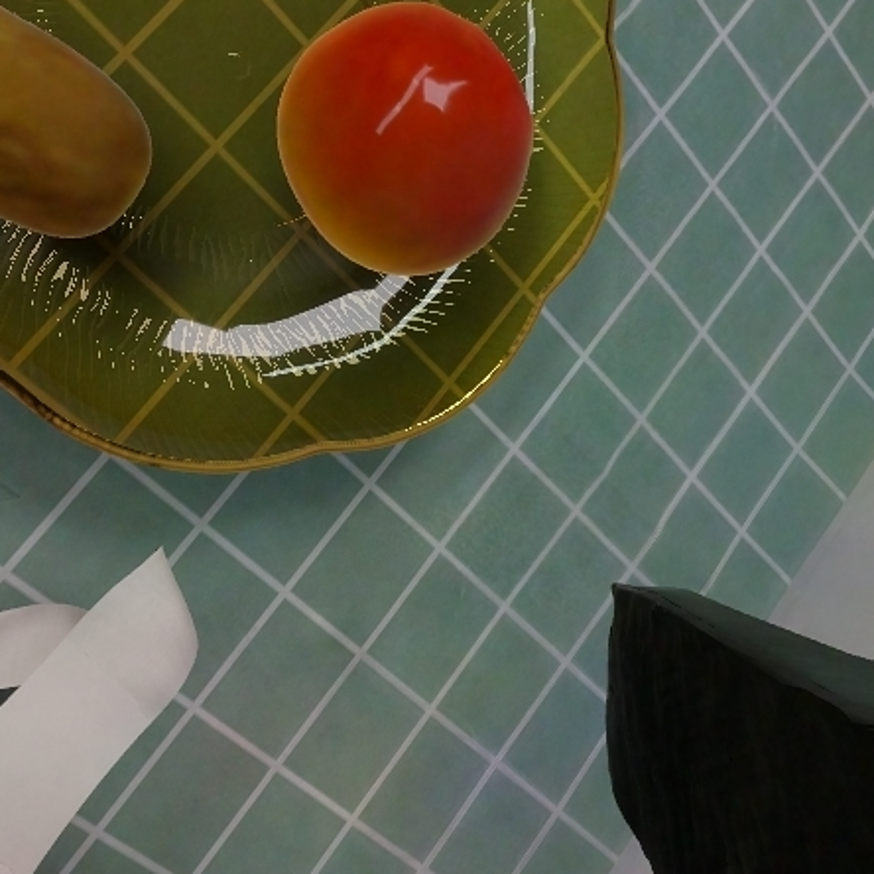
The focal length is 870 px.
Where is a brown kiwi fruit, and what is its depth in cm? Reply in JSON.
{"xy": [58, 134], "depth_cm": 21.0}
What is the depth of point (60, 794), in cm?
15.9
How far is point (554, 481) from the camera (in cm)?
33.8
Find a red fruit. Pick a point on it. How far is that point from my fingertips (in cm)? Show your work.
Where the fingertips would meet: at (271, 675), depth ≈ 11.4 cm
Red fruit: at (424, 124), depth ≈ 21.9 cm
Forward = object depth − fingertip depth = 21.9 − 11.4 = 10.5 cm
Right of the fingertips ≈ 2.9 cm
Down from the fingertips ≈ -10.1 cm
Distance = √(forward² + right² + down²) = √(10.5² + 2.9² + (-10.1)²) = 14.9 cm
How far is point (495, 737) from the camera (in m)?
0.336
